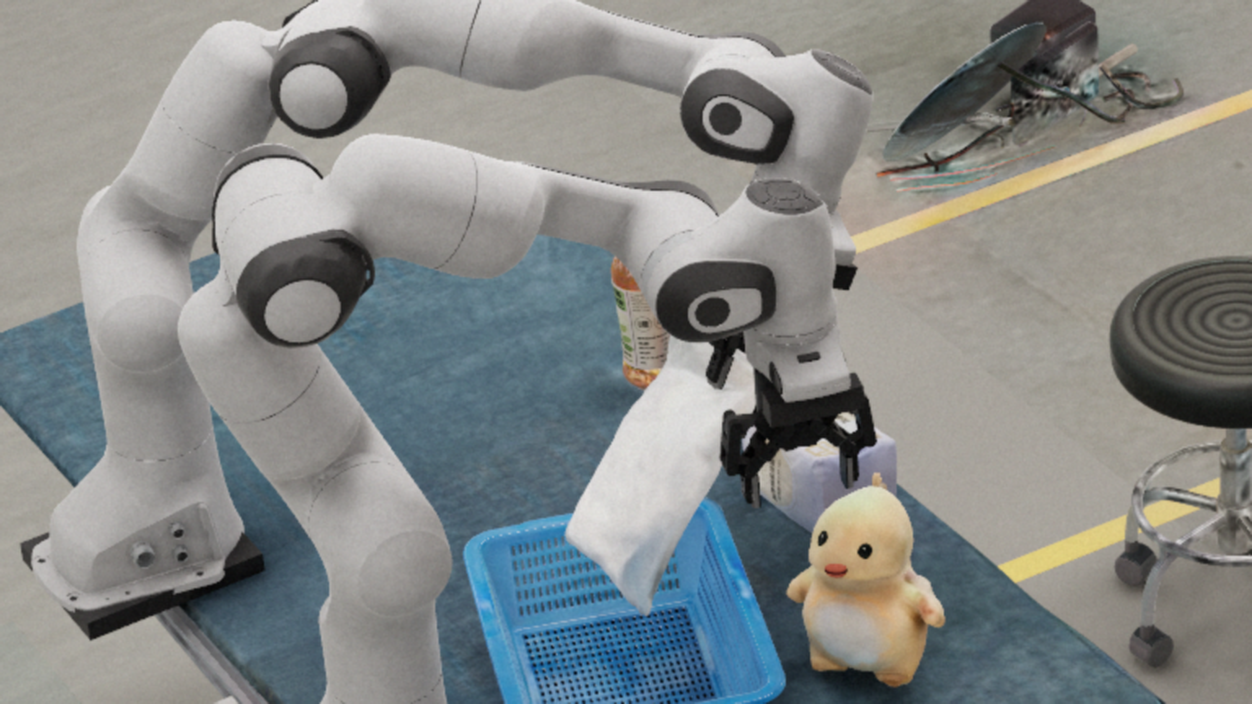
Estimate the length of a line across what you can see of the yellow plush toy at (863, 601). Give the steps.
Actual span ≈ 19.3 cm
Opposite edges: (828, 507), (896, 687)
Span in the image = √((896 − 828)² + (687 − 507)²) = 192 px
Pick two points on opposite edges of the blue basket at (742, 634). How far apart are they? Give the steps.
Actual span ≈ 27.1 cm
Opposite edges: (482, 630), (754, 598)
Span in the image = √((754 − 482)² + (630 − 598)²) = 274 px
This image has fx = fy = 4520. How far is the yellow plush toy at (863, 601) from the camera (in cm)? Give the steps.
Depth = focal length × actual span ÷ span in the image = 4520 × 19.3 ÷ 192 = 454.4 cm
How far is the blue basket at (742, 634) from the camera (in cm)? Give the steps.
Depth = focal length × actual span ÷ span in the image = 4520 × 27.1 ÷ 274 = 447.1 cm
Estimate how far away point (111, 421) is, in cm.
464.1
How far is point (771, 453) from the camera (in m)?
4.248
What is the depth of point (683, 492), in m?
4.432
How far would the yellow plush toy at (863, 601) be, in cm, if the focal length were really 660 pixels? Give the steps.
Depth = focal length × actual span ÷ span in the image = 660 × 19.3 ÷ 192 = 66.3 cm
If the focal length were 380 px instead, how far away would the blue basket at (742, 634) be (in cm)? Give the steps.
Depth = focal length × actual span ÷ span in the image = 380 × 27.1 ÷ 274 = 37.6 cm
